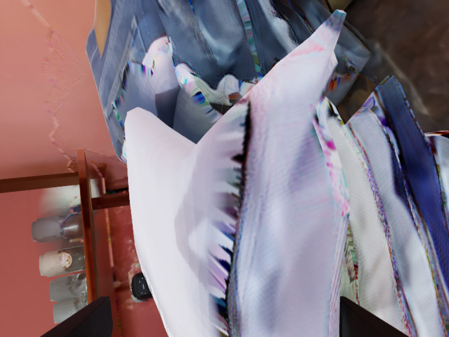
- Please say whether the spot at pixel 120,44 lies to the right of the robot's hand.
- No
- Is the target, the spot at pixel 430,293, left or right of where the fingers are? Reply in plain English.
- Right, judging by the image.
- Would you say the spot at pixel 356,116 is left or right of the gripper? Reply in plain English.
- My answer: right.
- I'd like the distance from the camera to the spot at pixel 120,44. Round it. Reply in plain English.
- Around 0.33 meters.
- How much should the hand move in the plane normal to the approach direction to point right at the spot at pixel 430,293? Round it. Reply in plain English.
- It's 0.11 meters right and 0.04 meters down.
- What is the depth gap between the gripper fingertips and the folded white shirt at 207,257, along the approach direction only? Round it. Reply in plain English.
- The folded white shirt at 207,257 is 0.01 meters ahead.
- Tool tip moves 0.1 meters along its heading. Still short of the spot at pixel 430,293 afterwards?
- No
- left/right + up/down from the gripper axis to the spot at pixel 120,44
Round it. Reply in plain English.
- Shift 0.10 meters left and 0.10 meters up.
